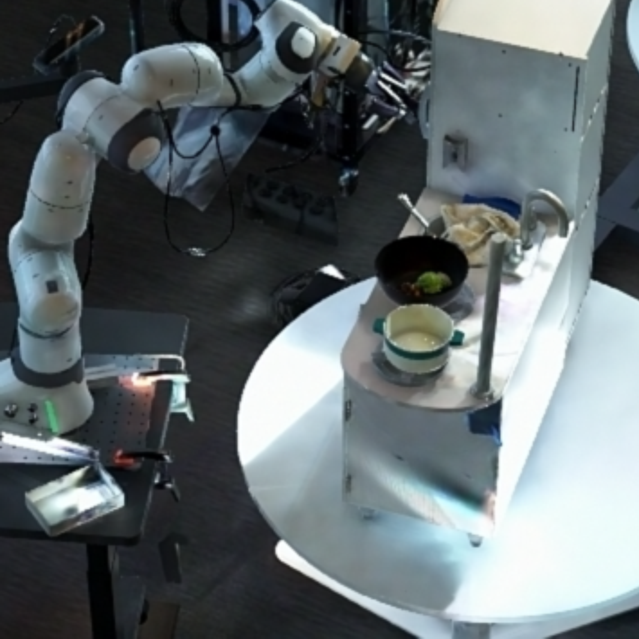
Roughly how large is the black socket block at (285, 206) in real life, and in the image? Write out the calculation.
Actual size ≈ 27.6 cm
Opposite edges: (243, 195), (338, 222)
Size in pixels = sqrt((338 - 243)^2 + (222 - 195)^2) = 99 px
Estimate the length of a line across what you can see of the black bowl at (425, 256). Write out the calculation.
Actual size ≈ 16.5 cm
Opposite edges: (376, 271), (467, 271)
Size in pixels = 467 - 376 = 91 px
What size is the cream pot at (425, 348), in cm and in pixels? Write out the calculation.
Actual size ≈ 13.2 cm
Opposite edges: (385, 354), (451, 321)
Size in pixels = sqrt((451 - 385)^2 + (354 - 321)^2) = 74 px
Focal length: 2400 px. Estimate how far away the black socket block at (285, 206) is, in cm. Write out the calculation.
Distance from the camera = focal length * actual size / size in pixels = 2400 * 27.6 / 99 = 669.1 cm
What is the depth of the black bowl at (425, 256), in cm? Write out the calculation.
Distance from the camera = focal length * actual size / size in pixels = 2400 * 16.5 / 91 = 435.2 cm
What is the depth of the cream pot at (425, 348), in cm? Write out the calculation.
Distance from the camera = focal length * actual size / size in pixels = 2400 * 13.2 / 74 = 428.1 cm
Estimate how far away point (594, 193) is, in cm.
483.0
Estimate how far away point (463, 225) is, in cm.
449.2
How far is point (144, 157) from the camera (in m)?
4.121
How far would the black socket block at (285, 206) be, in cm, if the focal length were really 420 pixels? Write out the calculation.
Distance from the camera = focal length * actual size / size in pixels = 420 * 27.6 / 99 = 117.1 cm
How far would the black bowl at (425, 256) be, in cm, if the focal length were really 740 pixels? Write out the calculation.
Distance from the camera = focal length * actual size / size in pixels = 740 * 16.5 / 91 = 134.2 cm
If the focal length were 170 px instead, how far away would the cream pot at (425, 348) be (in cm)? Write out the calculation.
Distance from the camera = focal length * actual size / size in pixels = 170 * 13.2 / 74 = 30.3 cm
